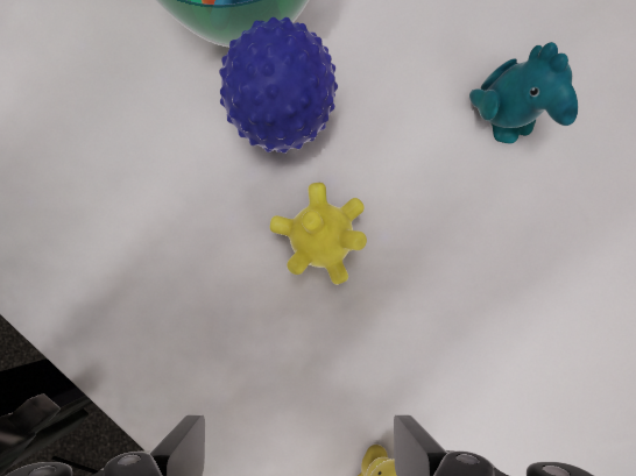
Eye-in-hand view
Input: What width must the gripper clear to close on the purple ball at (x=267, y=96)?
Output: roughly 0.078 meters
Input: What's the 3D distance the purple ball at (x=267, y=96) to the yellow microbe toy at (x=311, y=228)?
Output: approx 0.089 meters
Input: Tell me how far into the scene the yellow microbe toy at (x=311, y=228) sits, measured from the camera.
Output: I'd say 0.235 meters.
